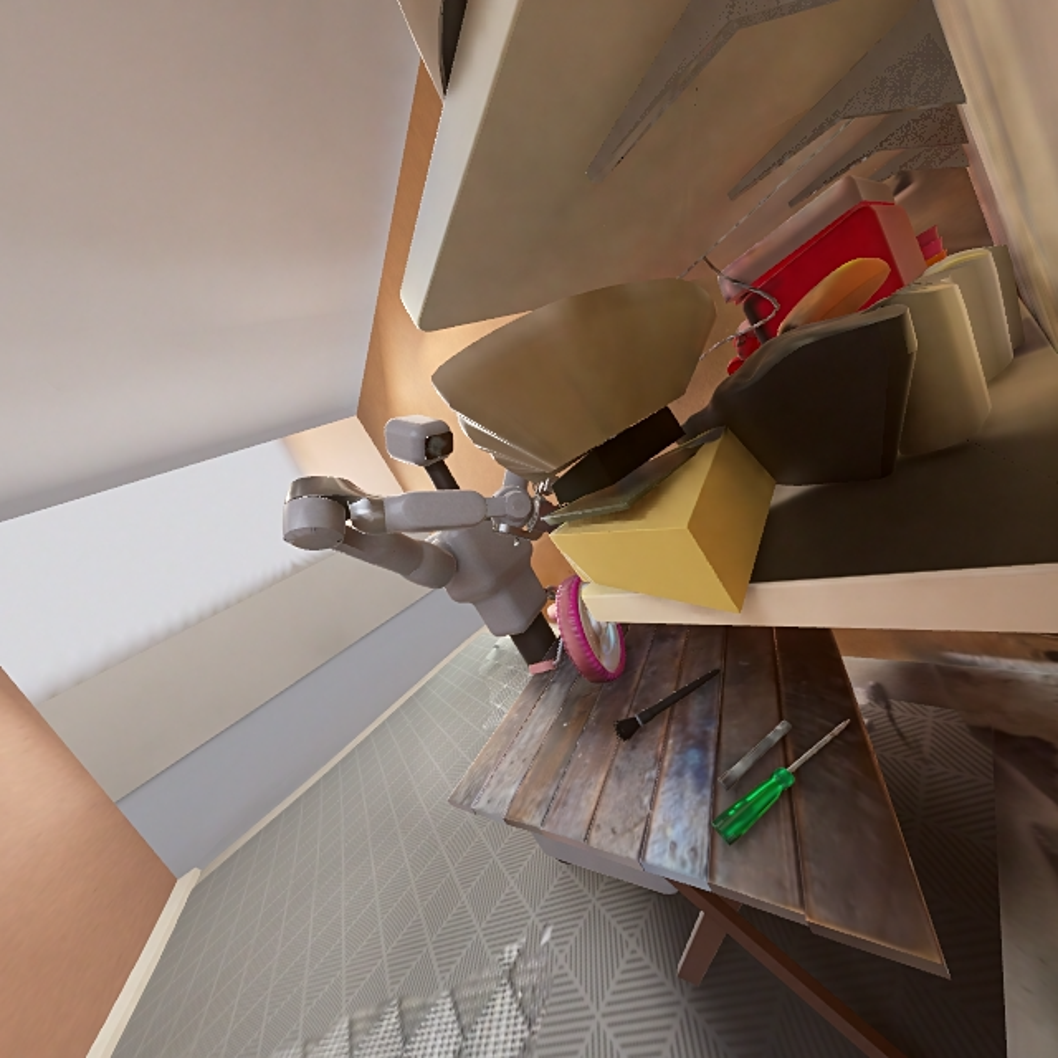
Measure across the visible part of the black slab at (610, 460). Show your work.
Physical span ≈ 15.6 cm
Edge pixels: (555, 498), (675, 418)
Span in pixels = √((675 − 555)² + (498 − 418)²) = 144 px
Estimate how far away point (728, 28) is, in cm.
18.4
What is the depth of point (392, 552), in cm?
70.8
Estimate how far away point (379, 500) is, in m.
0.599
